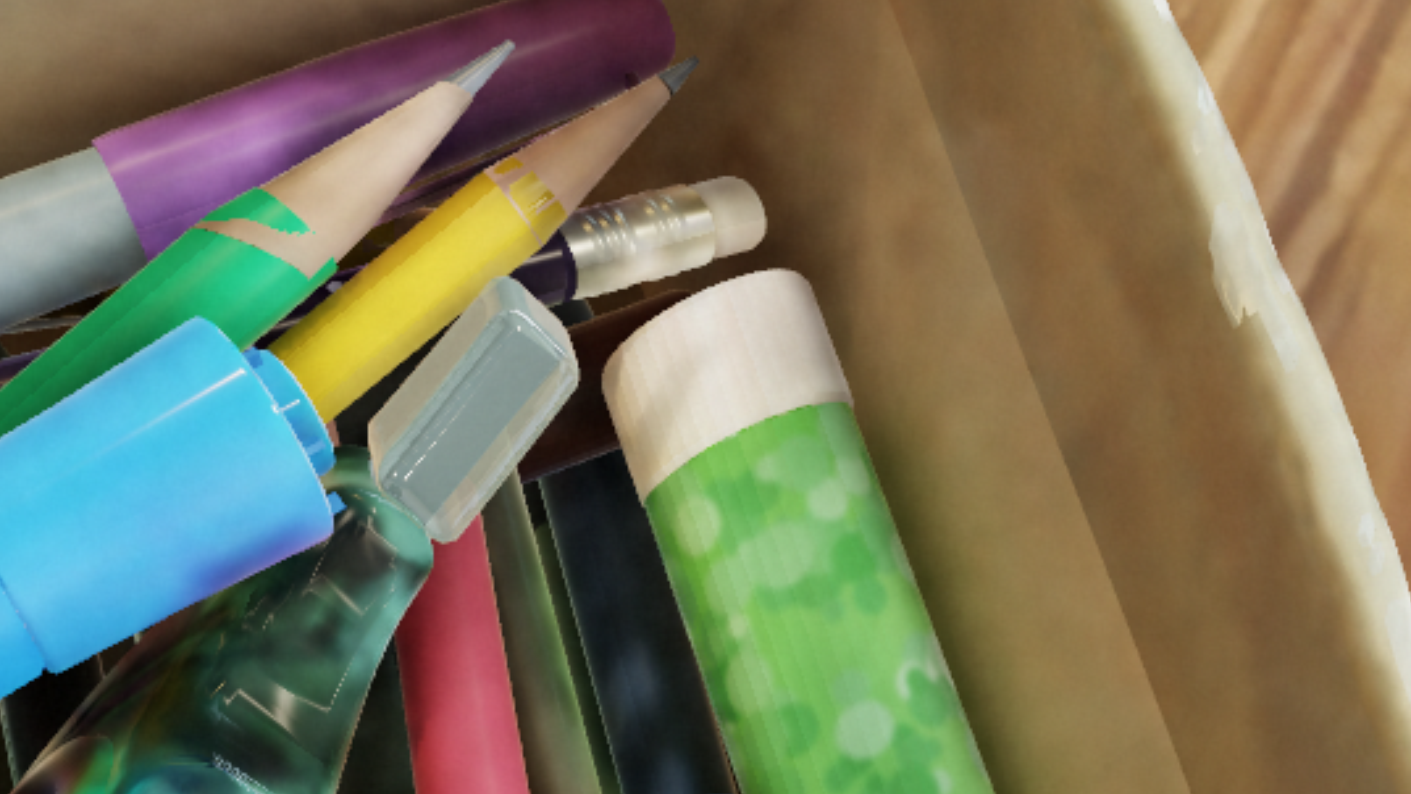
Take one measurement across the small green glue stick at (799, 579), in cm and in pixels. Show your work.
Real size: about 1.9 cm
Edges: (683, 620), (903, 544)
Apparent size = sqrt((903 - 683)^2 + (620 - 544)^2) = 233 px
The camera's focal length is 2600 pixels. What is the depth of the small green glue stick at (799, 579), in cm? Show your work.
Depth = focal length * real size / apparent size = 2600 * 1.9 / 233 = 21.2 cm
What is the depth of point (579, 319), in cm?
24.9
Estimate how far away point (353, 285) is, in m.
0.193
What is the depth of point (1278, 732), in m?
0.167
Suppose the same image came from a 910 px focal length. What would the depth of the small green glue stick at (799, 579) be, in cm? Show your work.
Depth = focal length * real size / apparent size = 910 * 1.9 / 233 = 7.4 cm
